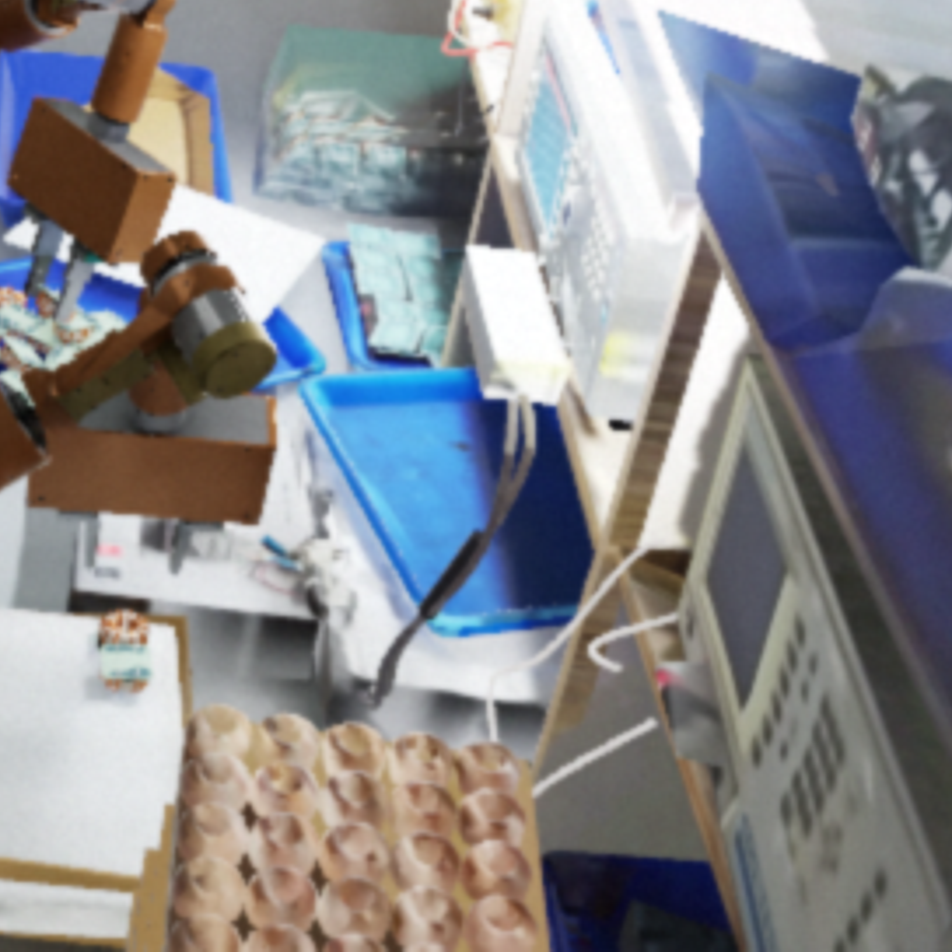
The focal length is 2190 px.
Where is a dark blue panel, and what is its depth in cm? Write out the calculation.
Pixel: (810, 180)
Edge pixels: (714, 234), (860, 165)
Apparent size = sqrt((860 - 714)^2 + (234 - 165)^2) = 161 px
Real size ≈ 9.4 cm
Depth = focal length * real size / apparent size = 2190 * 9.4 / 161 = 127.9 cm
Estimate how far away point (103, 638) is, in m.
1.56
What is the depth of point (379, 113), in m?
2.35
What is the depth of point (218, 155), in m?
2.31
